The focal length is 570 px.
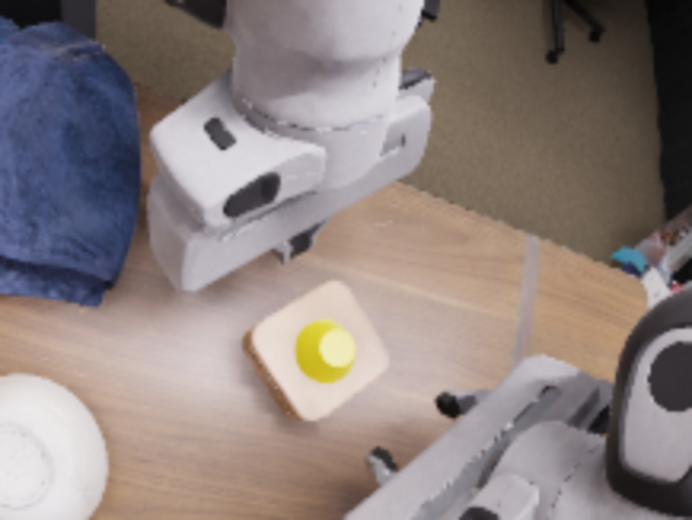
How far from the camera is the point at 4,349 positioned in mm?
424

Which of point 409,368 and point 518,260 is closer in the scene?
point 409,368

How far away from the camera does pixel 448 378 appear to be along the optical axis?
22.51 inches

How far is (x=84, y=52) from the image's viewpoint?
1.494 ft

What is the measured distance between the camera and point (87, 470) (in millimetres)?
393

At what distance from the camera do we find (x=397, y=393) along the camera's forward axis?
547 mm

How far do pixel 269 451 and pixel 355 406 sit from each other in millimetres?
92

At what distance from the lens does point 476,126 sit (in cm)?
182.0

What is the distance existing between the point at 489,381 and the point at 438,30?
1591 mm

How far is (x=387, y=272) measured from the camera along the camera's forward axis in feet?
1.889

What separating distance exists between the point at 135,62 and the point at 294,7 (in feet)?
4.629

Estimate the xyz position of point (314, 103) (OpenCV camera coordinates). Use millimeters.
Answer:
(-15, -71, 254)

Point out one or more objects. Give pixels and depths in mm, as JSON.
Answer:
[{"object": "yellow cup", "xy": [323, 365], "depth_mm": 447}, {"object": "white bowl", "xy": [4, 445], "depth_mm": 354}]

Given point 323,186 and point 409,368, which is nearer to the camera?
point 323,186

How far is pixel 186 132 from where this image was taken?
27.8 centimetres

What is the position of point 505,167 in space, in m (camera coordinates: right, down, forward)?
(0.524, -0.303, 1.822)

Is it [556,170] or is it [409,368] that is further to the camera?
[556,170]

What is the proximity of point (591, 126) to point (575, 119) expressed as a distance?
8.7 centimetres
